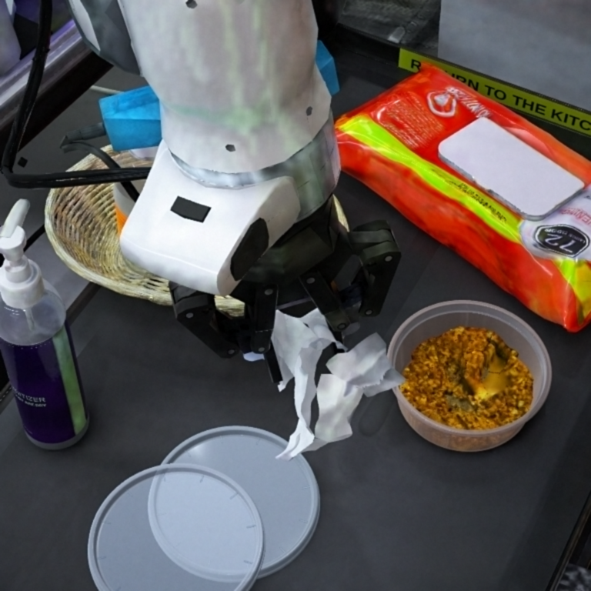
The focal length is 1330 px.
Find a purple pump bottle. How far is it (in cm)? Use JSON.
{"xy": [28, 344], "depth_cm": 84.9}
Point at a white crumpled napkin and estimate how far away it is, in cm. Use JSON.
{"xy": [356, 381], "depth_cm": 78.9}
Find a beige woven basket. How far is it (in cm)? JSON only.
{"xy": [93, 269], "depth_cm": 100.5}
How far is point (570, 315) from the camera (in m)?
0.981
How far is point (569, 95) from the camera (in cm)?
127.3
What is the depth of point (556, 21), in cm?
121.4
